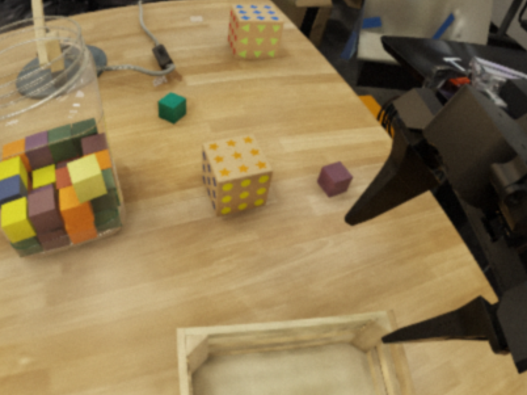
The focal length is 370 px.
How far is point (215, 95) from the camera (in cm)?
47.6
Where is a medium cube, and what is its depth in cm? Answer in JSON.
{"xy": [243, 179], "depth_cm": 33.1}
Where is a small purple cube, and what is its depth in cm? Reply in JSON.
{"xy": [334, 183], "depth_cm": 38.3}
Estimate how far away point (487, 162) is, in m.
0.128
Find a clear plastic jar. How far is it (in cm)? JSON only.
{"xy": [12, 87], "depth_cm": 17.6}
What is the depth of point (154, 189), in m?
0.373
